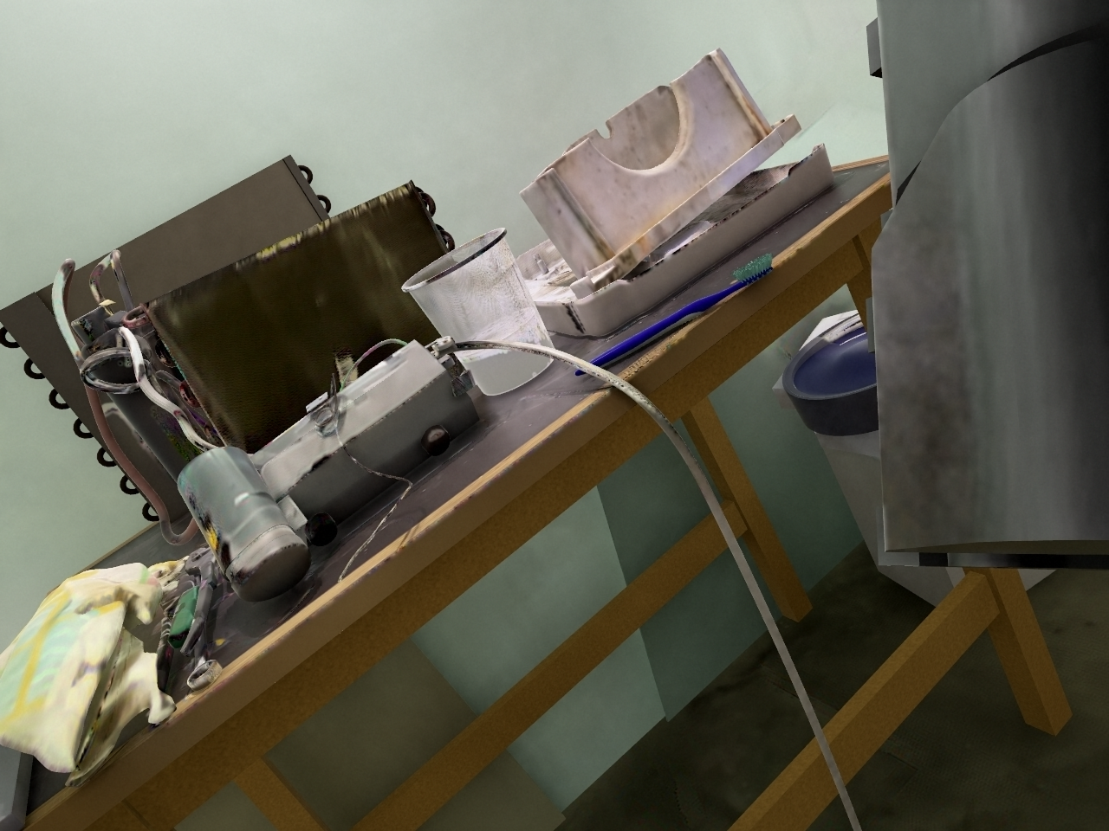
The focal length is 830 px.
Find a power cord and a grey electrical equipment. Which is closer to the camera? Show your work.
Power cord: at (476, 344), depth ≈ 74.3 cm
Grey electrical equipment: at (232, 506), depth ≈ 61.0 cm
Depths: 61.0 < 74.3
Closer to the camera: grey electrical equipment
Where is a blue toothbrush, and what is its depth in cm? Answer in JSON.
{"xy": [764, 263], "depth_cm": 68.6}
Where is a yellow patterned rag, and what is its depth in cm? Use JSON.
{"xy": [72, 653], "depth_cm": 53.9}
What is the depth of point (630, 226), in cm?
90.4
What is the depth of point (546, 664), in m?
1.256
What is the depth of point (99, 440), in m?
0.955
